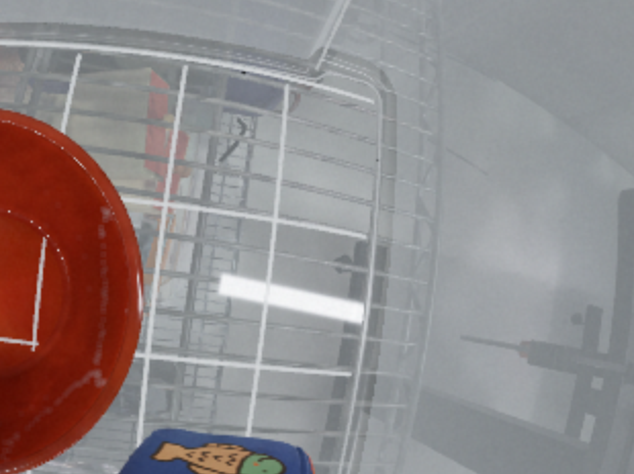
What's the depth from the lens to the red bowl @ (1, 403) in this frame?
Approximately 17.0 cm.
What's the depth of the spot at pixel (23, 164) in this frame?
Approximately 17.7 cm.
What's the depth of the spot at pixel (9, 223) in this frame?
Approximately 19.2 cm.
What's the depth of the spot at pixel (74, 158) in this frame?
Approximately 16.3 cm.
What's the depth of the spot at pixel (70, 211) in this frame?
Approximately 19.0 cm.
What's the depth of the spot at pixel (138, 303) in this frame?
Approximately 16.7 cm.
